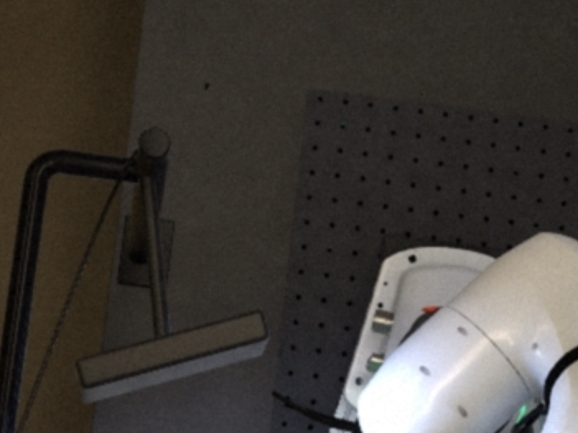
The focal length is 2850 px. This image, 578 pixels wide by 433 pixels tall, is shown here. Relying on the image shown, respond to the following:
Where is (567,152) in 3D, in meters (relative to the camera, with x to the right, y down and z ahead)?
(0.282, -0.065, 2.887)

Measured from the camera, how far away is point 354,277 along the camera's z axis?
2.844 metres

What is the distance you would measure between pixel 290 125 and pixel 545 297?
20.93 inches

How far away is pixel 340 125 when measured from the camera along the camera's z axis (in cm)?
287.5

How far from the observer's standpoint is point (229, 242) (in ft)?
9.358

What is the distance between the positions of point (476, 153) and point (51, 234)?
97.2 cm

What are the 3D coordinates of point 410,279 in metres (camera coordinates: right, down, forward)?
(0.117, 0.060, 2.751)

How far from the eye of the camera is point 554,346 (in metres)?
2.400

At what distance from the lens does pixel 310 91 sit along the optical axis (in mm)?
2876

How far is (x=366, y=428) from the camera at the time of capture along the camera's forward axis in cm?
243.3

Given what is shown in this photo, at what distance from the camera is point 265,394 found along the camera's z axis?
111.25 inches

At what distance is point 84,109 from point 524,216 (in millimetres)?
1018

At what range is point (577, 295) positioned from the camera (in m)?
2.428

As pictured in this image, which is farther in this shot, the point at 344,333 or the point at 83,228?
the point at 83,228

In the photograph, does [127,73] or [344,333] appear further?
[127,73]

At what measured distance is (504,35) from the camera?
291.7 centimetres

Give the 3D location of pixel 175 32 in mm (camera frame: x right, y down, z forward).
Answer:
(-115, -187, 2890)

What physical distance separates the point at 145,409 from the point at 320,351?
0.182 meters

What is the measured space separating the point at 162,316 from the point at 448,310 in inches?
9.75

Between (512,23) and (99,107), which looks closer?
(512,23)

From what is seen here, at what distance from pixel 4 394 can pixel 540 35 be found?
0.782m
